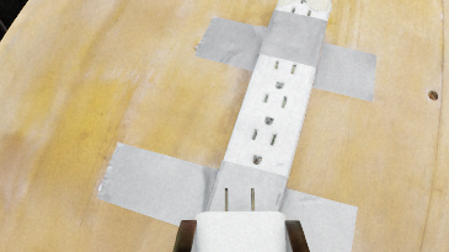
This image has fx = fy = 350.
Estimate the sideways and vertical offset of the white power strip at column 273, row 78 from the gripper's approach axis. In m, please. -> 0.024 m to the right, then 0.053 m up
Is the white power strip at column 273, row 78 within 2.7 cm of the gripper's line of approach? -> No
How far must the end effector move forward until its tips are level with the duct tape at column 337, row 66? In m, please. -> About 0.146 m
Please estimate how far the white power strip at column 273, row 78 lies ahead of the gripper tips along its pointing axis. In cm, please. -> About 11.1 cm
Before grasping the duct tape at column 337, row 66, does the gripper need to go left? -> No
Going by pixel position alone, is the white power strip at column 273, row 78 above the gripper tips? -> Yes
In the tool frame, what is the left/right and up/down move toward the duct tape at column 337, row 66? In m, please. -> 0.080 m to the right, then 0.058 m up
